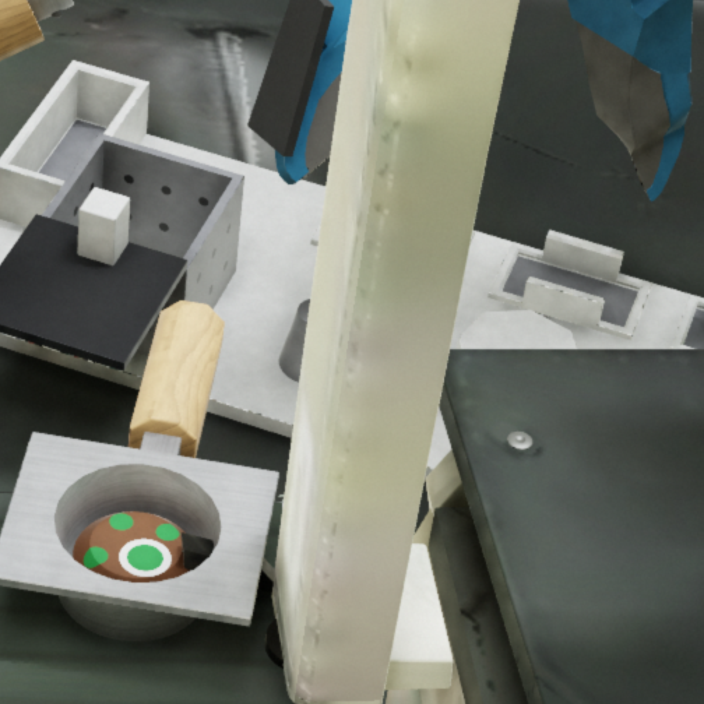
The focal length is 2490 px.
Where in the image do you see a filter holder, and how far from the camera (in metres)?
[46,523], 0.611 metres

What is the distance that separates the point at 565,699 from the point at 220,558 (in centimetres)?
9.1

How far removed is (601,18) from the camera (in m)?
0.842

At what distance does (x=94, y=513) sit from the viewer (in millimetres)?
632

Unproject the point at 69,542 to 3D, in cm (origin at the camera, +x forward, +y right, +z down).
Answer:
(62.7, -7.1, 4.8)

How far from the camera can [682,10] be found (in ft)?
2.727

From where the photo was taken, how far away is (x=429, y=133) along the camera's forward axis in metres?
0.489

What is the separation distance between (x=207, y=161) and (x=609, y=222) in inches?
6.45

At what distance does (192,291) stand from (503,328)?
0.112m

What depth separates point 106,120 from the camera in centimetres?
100.0

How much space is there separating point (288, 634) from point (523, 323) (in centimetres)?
30.3

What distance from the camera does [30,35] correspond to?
2.524ft

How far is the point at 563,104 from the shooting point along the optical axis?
1059mm

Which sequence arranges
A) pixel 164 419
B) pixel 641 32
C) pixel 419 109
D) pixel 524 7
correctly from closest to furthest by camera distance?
1. pixel 419 109
2. pixel 164 419
3. pixel 641 32
4. pixel 524 7

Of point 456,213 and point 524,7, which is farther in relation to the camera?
point 524,7

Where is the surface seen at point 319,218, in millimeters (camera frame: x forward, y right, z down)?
(974, -13, -52)

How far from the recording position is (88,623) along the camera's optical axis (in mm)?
614

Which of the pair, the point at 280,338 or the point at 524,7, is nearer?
the point at 280,338
